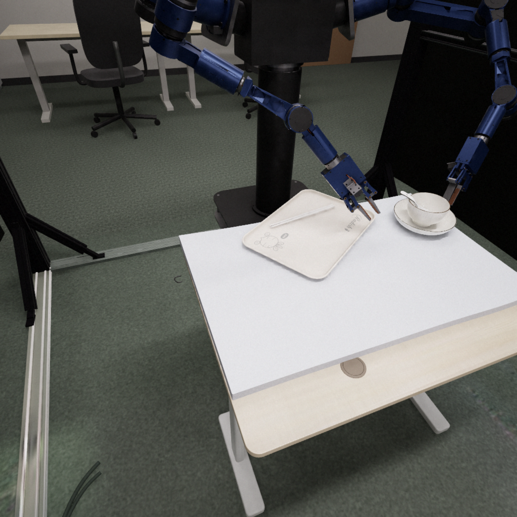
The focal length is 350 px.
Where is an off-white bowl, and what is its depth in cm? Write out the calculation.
Location: (437, 202)
Edges: (428, 192), (428, 226)
Apparent size = 226 - 192 = 34 px
True size ≈ 10.6 cm
Depth = focal length · true size / apparent size = 350 · 10.6 / 34 = 109.1 cm
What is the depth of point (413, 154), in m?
2.517
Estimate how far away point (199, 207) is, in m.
2.339
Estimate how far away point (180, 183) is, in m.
2.577
